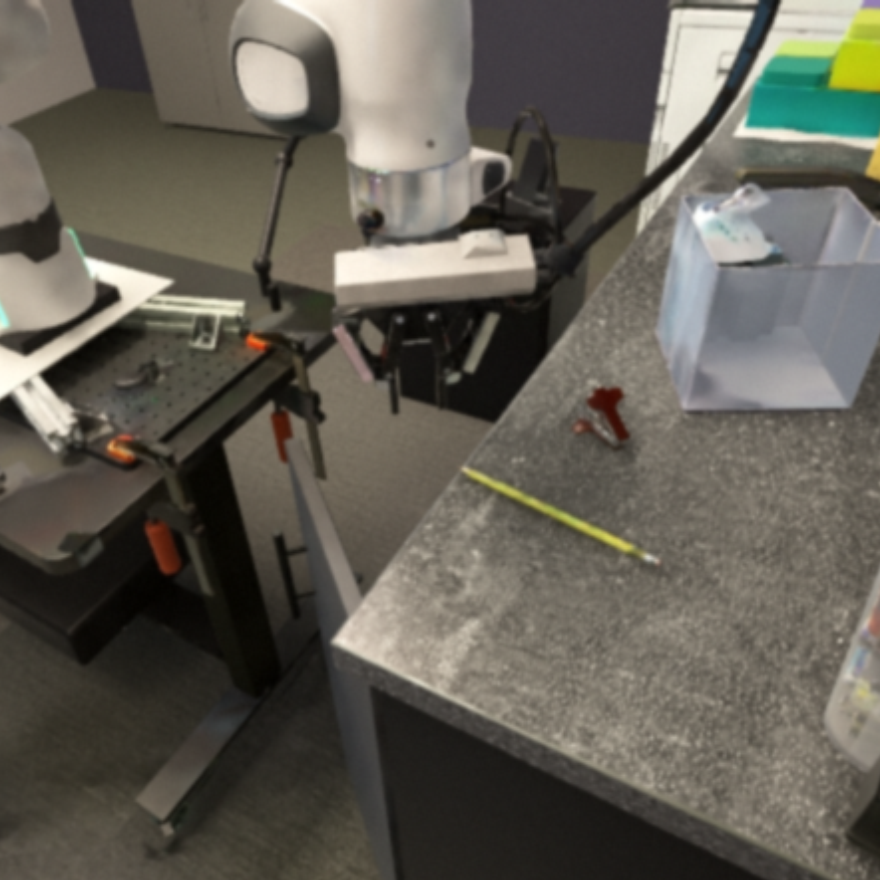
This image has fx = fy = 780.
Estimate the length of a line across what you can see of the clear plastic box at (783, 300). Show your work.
Real span ≈ 21.5 cm
Edge pixels: (783, 191), (783, 412)
Span in the image = 412 - 191 = 221 px
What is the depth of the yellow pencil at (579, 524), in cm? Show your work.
Real span ≈ 19.2 cm
Edge pixels: (458, 466), (658, 563)
Span in the image = sqrt((658 - 458)^2 + (563 - 466)^2) = 222 px
Depth = focal length * real span / span in the image = 780 * 19.2 / 222 = 67.5 cm
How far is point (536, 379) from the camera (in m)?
0.817
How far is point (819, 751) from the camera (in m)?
0.495
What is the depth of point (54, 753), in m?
1.512
